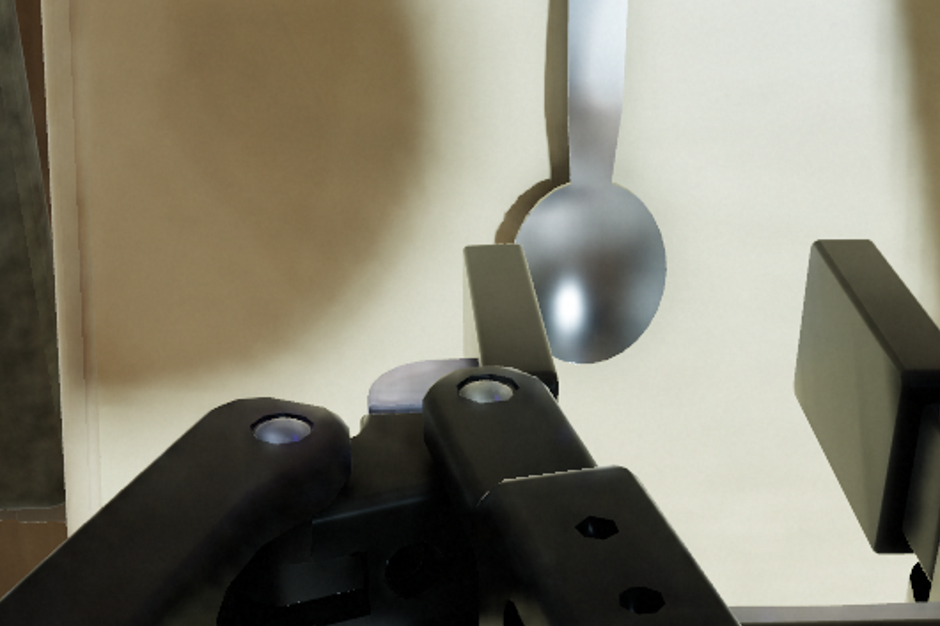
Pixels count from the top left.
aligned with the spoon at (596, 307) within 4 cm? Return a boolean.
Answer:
False
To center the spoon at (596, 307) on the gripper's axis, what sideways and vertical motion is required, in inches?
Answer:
0.4 in right / 2.2 in down
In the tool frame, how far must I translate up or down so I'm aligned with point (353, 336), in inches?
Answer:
2.5 in down
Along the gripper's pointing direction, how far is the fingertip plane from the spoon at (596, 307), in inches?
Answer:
5.2 in
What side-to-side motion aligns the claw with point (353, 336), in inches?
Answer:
1.7 in left
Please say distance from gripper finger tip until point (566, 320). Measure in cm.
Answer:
14.3 cm
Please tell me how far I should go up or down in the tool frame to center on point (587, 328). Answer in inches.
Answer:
2.4 in down
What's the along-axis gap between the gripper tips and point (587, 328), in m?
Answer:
0.130 m
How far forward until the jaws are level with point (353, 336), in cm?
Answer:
13.6 cm
